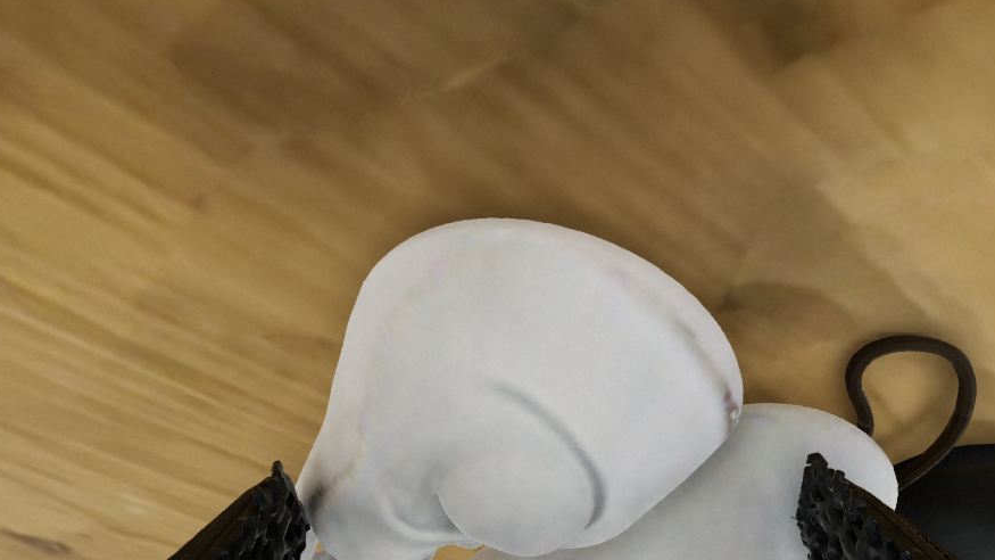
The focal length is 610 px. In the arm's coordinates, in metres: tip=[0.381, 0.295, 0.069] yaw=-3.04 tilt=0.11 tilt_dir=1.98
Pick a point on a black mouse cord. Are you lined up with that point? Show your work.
Black mouse cord: at (961, 368)
Going straight down, the gripper lands at: (546, 414)
Gap right in the image ≈ 0.091 m
Gap up in the image ≈ 0.000 m
Image right, in the arm's axes = (cos(yaw), sin(yaw)) = (cos(-3.04), sin(-3.04)) = (-0.995, -0.101)
Image up, in the arm's axes = (-sin(yaw), cos(yaw)) = (0.101, -0.995)
Move = gap right · image right + gap up · image up = 0.091 · (-0.995, -0.101) + 0.000 · (0.101, -0.995) = (-0.091, -0.009) m
Target = tip + move = (0.381, 0.295) + (-0.091, -0.009) = (0.290, 0.286) m
Length of the move = √((-0.091)² + (-0.009)²) = 0.091 m
Lined up (within 0.02 m)? 0.091 ≥ 0.02, so no
